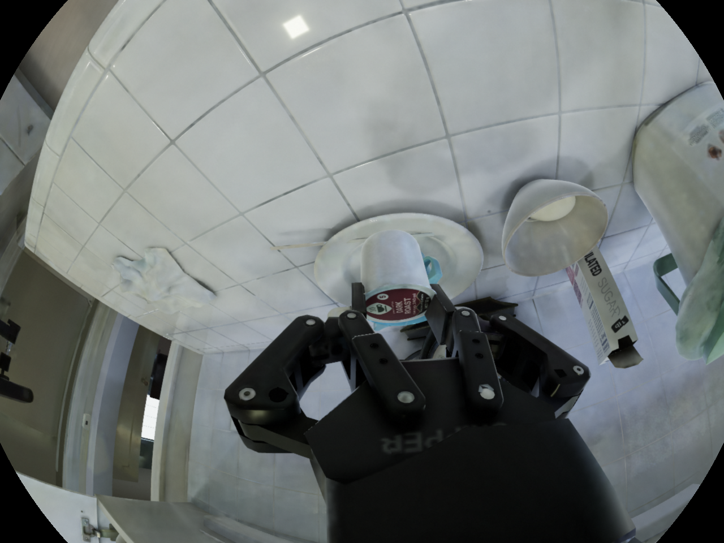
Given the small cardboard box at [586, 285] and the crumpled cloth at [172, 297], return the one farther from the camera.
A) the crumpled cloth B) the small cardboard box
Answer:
A
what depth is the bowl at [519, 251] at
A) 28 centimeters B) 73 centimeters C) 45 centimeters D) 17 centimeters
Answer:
A
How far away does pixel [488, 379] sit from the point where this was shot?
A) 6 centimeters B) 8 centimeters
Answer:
B
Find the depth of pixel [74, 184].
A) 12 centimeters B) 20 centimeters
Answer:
B
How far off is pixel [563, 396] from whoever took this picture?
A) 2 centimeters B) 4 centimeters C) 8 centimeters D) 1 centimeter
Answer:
C
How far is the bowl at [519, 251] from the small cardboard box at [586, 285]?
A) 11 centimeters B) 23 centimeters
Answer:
A
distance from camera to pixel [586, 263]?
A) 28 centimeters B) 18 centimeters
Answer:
A
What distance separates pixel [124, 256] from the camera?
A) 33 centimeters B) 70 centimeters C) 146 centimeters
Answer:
A
